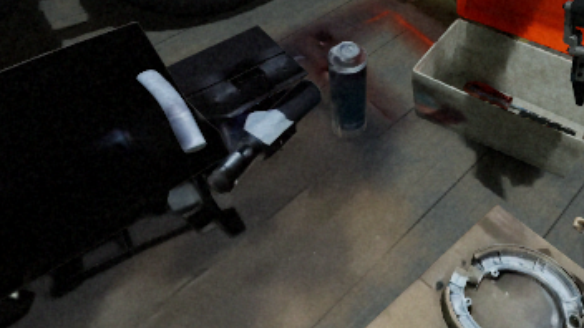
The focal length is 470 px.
What is the depth value of the spray can seen at (342, 95)? Measure in cm.
82.9

Could you figure out which of the point at (408, 299) and the toolbox seen at (530, 2) is farther away?
toolbox seen at (530, 2)

Could you estimate how far the silver combination wrench seen at (581, 229) is from the camera? Measure in cm.
37.2

How far does the camera sit from the point at (221, 95)? Measure in cm.
92.6

What's the range from the camera to the point at (493, 222)? Measure in cm.
50.7

What depth does the camera see the point at (306, 249) at? Measure in cm.
78.9

I want to know how far the point at (267, 216) is from the camera. Measure in cm.
84.0

